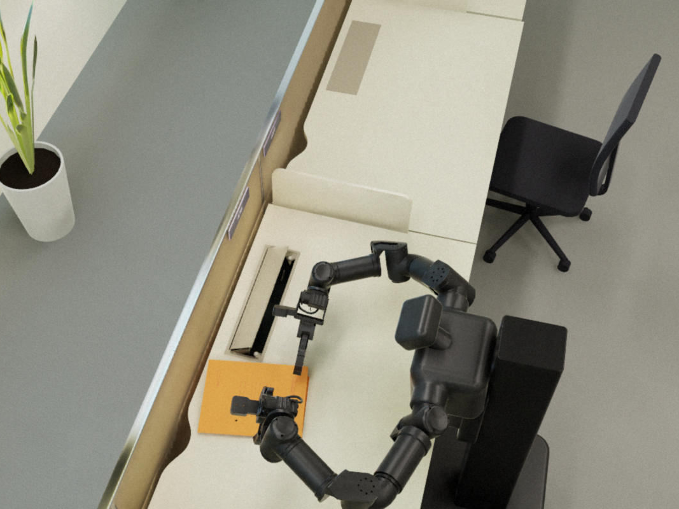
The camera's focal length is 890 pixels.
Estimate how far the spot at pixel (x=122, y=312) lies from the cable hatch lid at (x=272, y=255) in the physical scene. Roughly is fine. 1.1 metres
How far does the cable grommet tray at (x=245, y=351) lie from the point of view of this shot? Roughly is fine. I'd estimate 3.1 metres.
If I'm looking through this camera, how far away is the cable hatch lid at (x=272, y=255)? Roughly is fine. Estimated at 3.3 metres.
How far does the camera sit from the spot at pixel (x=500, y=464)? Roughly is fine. The depth is 2.9 metres.
